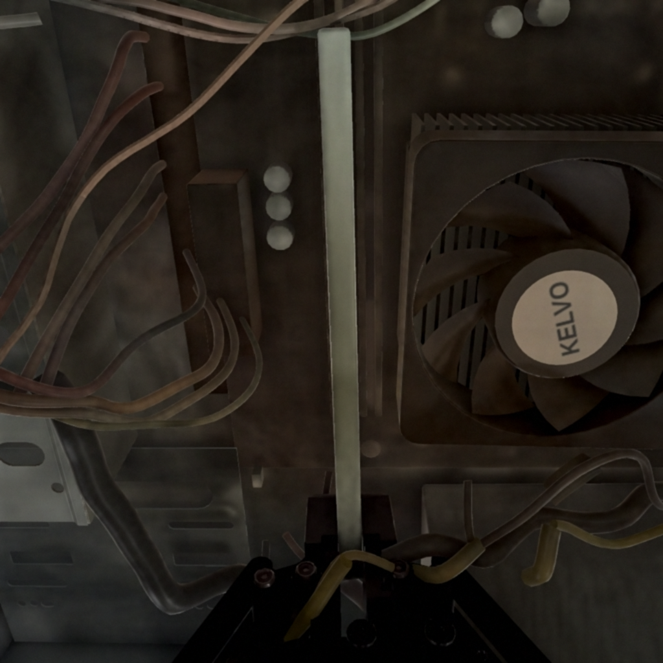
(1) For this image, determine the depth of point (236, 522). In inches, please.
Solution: 9.5
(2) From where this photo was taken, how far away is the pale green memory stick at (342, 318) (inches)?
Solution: 5.3
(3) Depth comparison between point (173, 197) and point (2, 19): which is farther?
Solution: point (173, 197)
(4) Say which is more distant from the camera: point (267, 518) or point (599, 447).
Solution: point (267, 518)
